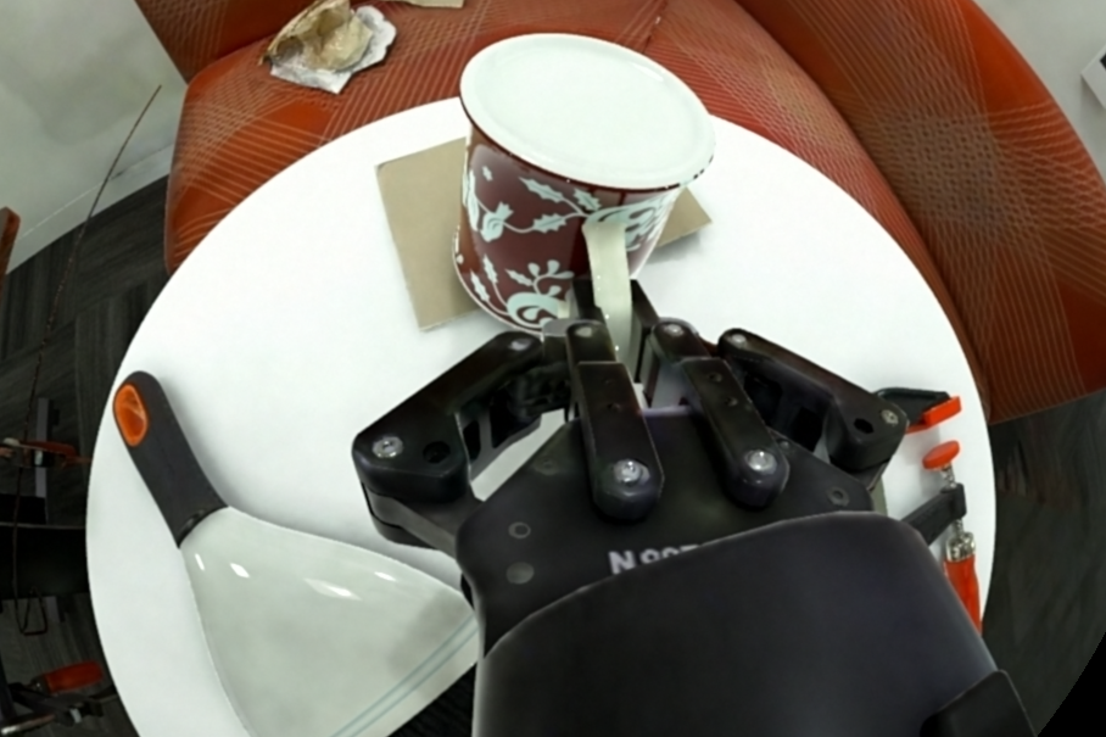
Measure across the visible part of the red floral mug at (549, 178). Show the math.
True span: about 7.5 cm
Opposite edges: (466, 144), (663, 226)
Span in the image = sqrt((663 - 466)^2 + (226 - 144)^2) = 213 px
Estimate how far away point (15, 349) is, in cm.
95.0
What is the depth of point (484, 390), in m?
0.105
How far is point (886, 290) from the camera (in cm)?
23.2
